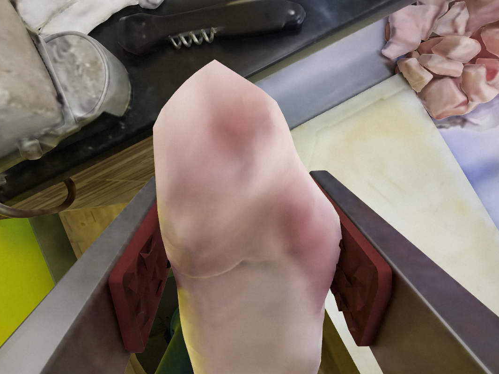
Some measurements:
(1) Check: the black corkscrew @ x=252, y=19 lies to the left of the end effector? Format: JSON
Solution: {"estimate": false}
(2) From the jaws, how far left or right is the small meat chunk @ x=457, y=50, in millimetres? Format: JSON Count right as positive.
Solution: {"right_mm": 275}
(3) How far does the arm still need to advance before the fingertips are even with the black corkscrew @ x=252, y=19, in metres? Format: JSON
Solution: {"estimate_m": 0.132}
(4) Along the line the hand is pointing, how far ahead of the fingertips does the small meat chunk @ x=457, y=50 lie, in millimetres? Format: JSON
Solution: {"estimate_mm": 271}
